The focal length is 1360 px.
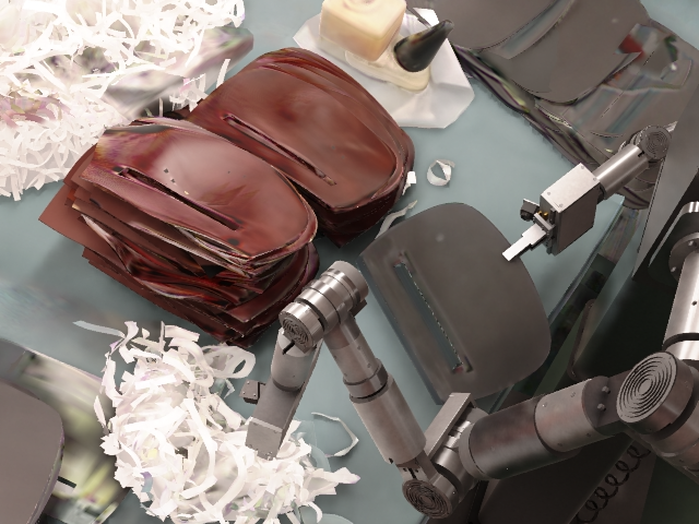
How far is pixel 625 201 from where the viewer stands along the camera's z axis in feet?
7.612

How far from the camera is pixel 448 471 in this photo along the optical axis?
174.3cm

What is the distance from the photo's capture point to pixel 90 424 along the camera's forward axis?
1.987m

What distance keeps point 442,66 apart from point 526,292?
51.0 centimetres

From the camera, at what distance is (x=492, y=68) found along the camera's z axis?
7.834 feet

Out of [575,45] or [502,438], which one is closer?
[502,438]

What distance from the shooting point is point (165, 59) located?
2.316 metres

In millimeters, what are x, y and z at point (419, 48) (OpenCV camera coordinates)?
(119, -361, 2306)

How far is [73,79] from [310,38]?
1.388 ft

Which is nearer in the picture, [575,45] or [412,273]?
[412,273]

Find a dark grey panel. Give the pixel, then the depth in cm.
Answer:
(506,334), 206.0 cm

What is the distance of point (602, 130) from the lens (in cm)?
233.6

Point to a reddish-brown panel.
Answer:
(328, 128)

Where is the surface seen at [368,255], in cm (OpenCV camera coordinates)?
(3.0, -0.9, 213.2)

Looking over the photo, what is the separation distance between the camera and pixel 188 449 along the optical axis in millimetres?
1908

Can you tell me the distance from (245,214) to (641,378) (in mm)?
653

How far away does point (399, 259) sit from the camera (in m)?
2.129

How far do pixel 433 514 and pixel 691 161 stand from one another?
55.5cm

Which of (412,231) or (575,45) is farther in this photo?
(575,45)
